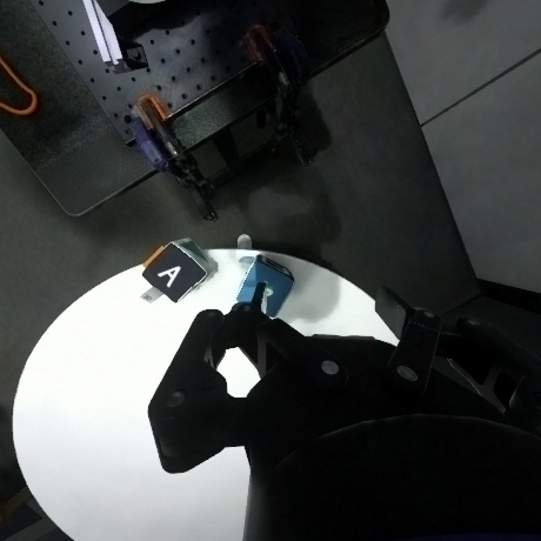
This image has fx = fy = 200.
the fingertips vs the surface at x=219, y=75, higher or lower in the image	Lower.
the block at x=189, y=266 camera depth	12.5 inches.
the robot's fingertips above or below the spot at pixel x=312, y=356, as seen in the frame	Above.
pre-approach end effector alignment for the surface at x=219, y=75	5.1 inches left, then 9.5 inches up.
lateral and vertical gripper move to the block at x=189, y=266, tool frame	7.1 inches left, then 1.4 inches down.
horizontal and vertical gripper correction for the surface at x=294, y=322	0.1 inches left, then 7.6 inches down.
